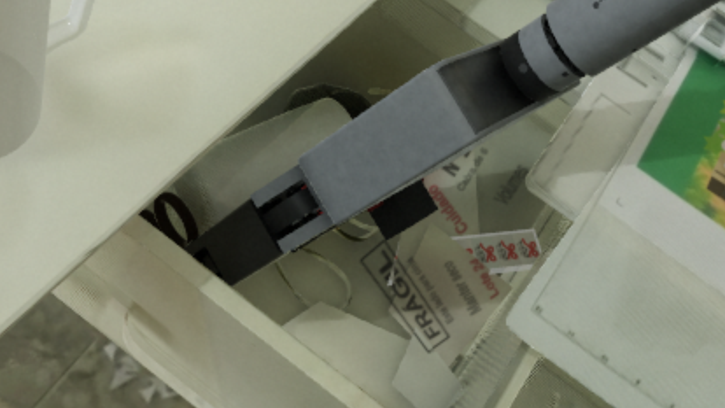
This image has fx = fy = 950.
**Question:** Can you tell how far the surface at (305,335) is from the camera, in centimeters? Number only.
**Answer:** 74.8

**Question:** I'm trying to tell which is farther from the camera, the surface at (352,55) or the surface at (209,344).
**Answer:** surface at (352,55)

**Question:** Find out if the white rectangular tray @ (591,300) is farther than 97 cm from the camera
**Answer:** No

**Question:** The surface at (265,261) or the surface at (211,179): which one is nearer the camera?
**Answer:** surface at (265,261)

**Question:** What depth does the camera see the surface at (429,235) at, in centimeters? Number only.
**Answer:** 81.9

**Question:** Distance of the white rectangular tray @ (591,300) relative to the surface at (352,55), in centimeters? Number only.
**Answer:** 36.2

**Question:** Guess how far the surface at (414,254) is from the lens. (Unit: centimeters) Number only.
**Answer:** 81.3

